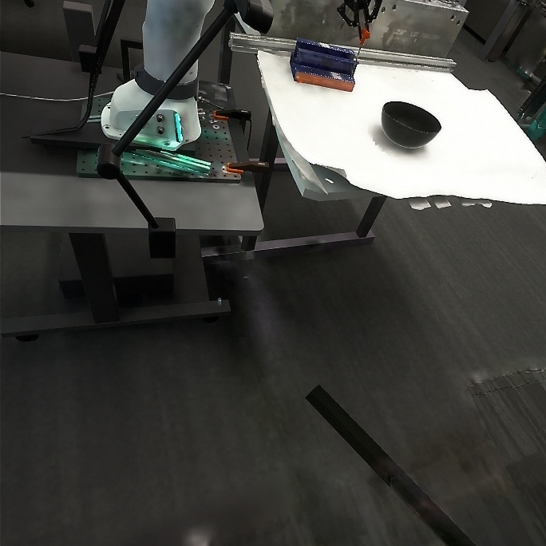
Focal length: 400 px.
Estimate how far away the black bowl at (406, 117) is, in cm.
108.3
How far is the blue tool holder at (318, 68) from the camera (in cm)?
126.5
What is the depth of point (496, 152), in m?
1.255
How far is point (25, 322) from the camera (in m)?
1.360
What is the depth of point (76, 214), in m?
0.804
